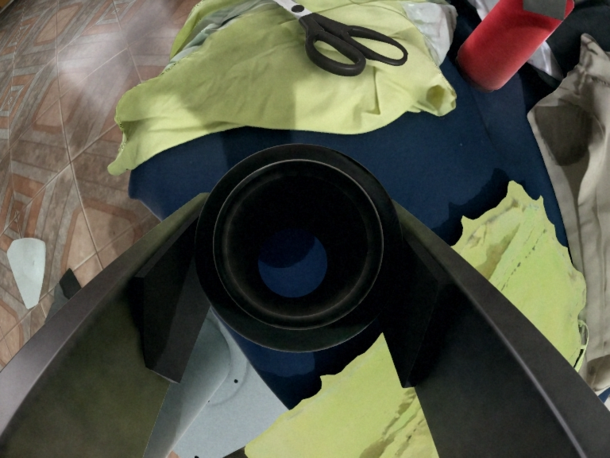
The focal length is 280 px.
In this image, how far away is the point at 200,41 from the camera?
0.677 feet

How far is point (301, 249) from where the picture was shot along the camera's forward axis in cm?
19.3

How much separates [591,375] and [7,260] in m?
1.974

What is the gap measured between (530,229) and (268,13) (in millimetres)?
296

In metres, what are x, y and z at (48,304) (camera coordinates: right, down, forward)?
(-1.131, 0.335, 0.861)

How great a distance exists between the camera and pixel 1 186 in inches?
36.08

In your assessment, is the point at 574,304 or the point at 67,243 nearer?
the point at 574,304

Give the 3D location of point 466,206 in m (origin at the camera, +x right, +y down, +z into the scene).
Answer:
(0.130, -0.018, 0.202)

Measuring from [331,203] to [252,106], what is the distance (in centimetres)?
14.6

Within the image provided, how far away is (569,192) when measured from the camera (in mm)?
198

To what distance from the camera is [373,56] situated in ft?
0.604

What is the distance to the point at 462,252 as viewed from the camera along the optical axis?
0.596 ft

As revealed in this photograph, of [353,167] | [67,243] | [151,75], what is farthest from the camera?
[151,75]

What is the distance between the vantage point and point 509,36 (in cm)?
14.5

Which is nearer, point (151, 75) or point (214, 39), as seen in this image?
point (214, 39)

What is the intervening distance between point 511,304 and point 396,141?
0.637 ft

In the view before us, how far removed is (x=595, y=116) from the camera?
147mm
